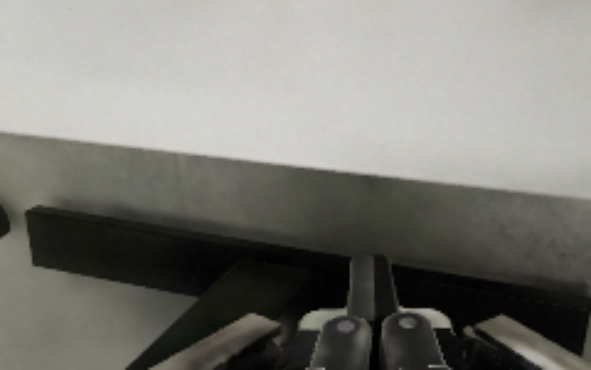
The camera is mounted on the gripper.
Pick the nearer of the spot at pixel (50,124) and the spot at pixel (220,267). -> The spot at pixel (50,124)
In this picture, how far from the camera is the spot at pixel (493,312)? Round it. Spell it out. -> Sixty-five centimetres
Quick one: the spot at pixel (530,43) nearer the lens than the spot at pixel (245,349)? Yes or no? -> No
Could you estimate how far the spot at pixel (350,82) is from the camera? Round it. Spell it out. -> Twenty centimetres
How far is the spot at pixel (326,87) from me, looking through this camera? Round it. Spell it out. -> Twenty-one centimetres
